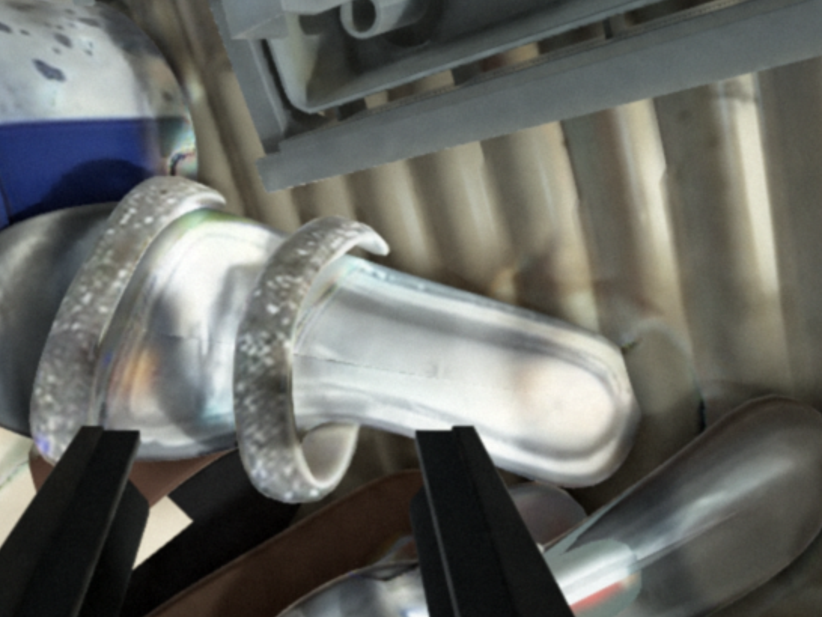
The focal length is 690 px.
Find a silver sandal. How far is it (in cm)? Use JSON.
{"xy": [228, 291], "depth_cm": 23.1}
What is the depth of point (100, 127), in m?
0.252
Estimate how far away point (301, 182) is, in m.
0.216
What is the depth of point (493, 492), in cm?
12.3
